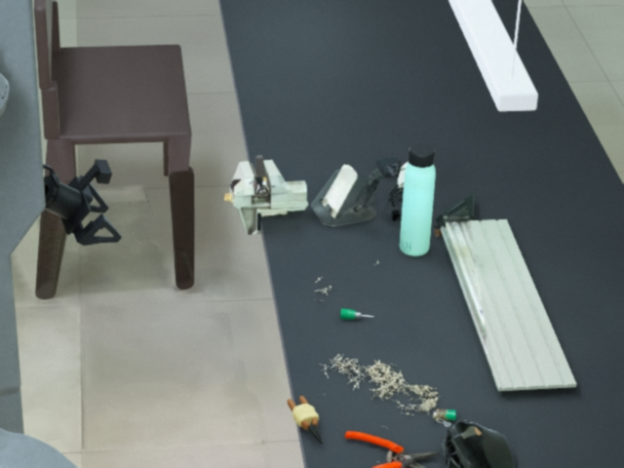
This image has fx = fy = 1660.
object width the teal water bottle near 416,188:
6 cm
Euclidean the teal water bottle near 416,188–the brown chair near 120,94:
155 cm
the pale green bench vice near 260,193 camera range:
335 cm
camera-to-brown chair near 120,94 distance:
456 cm
